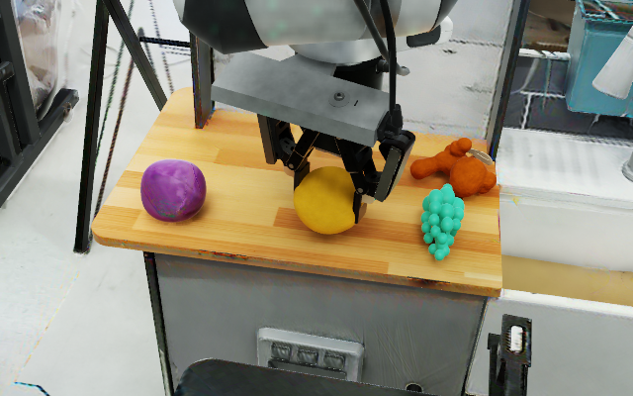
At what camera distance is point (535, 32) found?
192.1cm

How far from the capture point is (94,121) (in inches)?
56.23

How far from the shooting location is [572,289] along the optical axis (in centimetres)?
81.1

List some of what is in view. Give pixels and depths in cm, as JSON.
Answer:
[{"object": "teal bumpy toy", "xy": [448, 206], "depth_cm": 70.1}, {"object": "rounded yellow toy", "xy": [316, 195], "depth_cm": 68.7}, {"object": "lumpy orange toy", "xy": [472, 176], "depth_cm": 75.4}]

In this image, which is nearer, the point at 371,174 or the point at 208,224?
the point at 371,174

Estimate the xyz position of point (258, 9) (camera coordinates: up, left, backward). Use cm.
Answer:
(10.7, 3.3, -42.1)

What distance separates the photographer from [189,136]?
0.847m

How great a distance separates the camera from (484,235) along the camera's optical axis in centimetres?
72.7

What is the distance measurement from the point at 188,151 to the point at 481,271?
34.7cm

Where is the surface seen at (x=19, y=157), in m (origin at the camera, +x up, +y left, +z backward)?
(0.091, 0.678, -1.685)

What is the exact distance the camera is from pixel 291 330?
30.00 inches

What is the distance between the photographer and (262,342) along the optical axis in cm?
76.4

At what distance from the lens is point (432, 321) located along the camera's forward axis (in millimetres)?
716

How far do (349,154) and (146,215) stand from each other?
22.6cm

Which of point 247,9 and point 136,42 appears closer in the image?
point 247,9

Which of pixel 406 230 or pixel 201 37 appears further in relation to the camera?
pixel 406 230

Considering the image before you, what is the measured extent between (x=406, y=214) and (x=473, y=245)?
0.245 ft

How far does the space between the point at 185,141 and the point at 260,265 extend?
0.700ft
